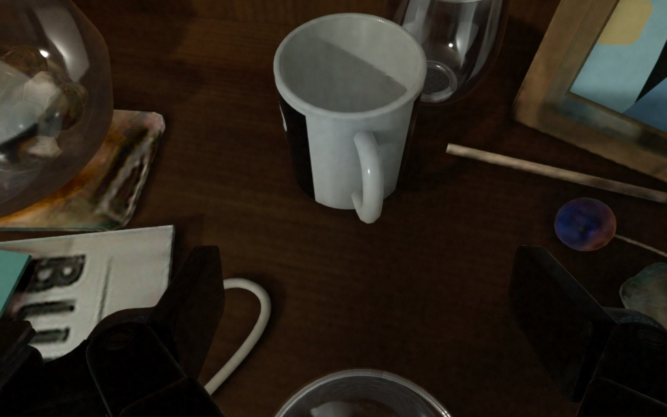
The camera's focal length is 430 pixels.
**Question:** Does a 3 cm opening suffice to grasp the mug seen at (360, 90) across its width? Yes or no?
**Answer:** no

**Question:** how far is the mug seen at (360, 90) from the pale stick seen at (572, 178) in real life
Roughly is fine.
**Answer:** 15 cm

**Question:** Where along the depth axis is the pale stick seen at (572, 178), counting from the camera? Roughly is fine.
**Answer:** 28 cm

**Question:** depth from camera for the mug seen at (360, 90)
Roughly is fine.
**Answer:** 29 cm

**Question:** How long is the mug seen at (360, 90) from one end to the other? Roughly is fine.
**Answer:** 11 cm

